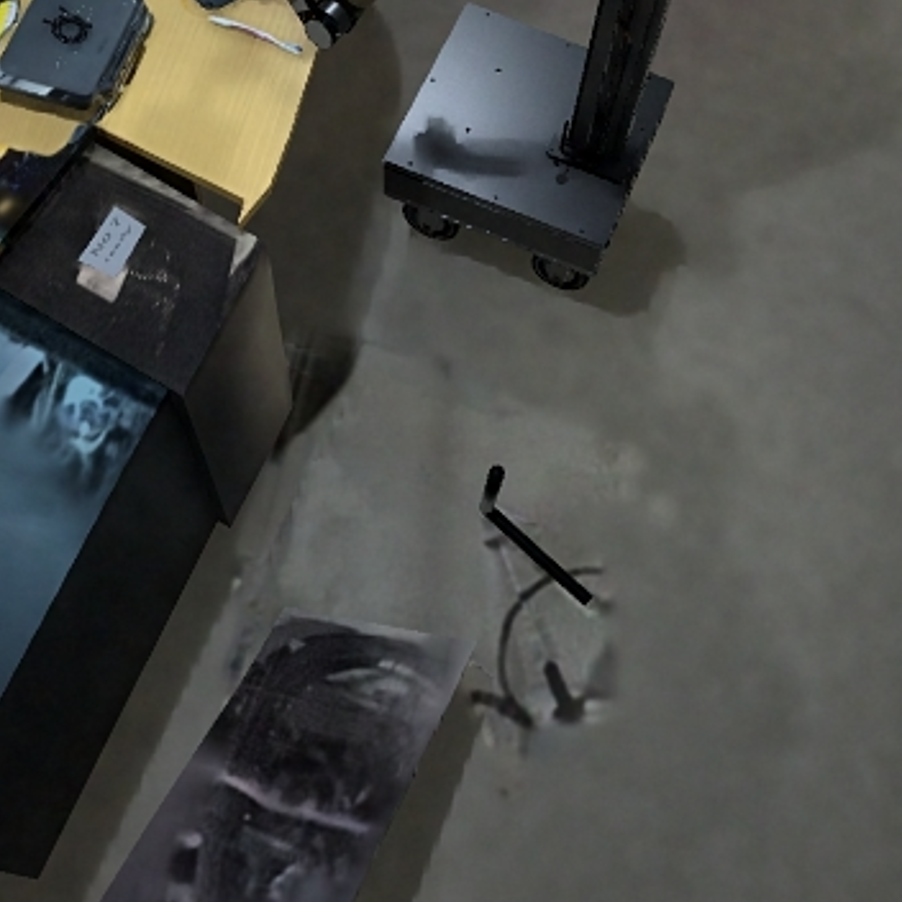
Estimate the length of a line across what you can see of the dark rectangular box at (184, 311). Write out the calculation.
Real span ≈ 33.4 cm
Endpoints: (128, 366), (258, 239)
Span in the image = √((258 − 128)² + (366 − 239)²) = 182 px
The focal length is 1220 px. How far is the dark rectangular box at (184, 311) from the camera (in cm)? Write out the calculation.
Depth = focal length × real span / span in the image = 1220 × 33.4 / 182 = 223.9 cm
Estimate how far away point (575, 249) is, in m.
2.77
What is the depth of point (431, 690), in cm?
248.0
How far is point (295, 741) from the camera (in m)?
2.39
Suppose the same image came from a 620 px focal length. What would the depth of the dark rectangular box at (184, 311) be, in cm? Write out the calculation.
Depth = focal length × real span / span in the image = 620 × 33.4 / 182 = 113.8 cm
